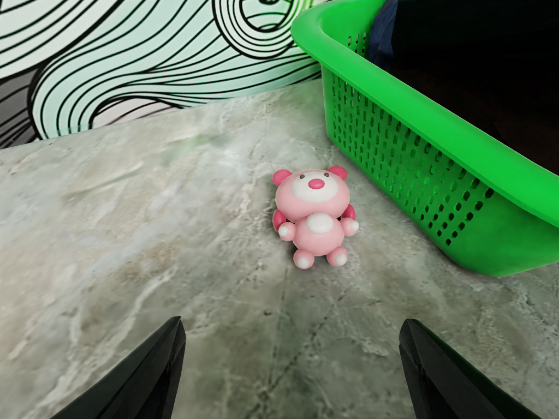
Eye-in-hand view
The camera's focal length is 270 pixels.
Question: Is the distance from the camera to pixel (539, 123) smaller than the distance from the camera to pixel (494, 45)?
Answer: yes

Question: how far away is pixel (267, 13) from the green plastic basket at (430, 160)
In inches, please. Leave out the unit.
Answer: 10.3

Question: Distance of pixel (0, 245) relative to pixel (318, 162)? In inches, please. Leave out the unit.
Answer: 10.2

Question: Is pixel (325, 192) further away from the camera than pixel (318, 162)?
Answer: no

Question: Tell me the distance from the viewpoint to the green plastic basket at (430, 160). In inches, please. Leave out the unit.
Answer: 5.9

